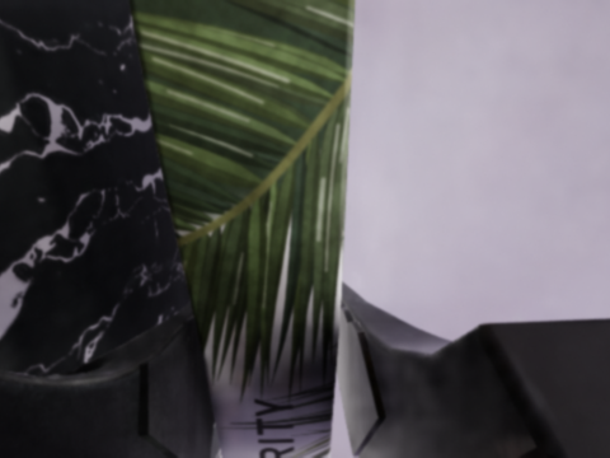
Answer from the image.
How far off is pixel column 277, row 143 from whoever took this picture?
About 70 mm.
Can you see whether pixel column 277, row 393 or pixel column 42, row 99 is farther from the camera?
Farther: pixel column 42, row 99
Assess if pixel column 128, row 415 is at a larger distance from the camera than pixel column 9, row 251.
No
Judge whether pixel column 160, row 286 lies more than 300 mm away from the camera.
No
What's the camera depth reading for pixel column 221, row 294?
That's 87 mm.
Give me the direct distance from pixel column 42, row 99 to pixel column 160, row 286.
Close to 129 mm.
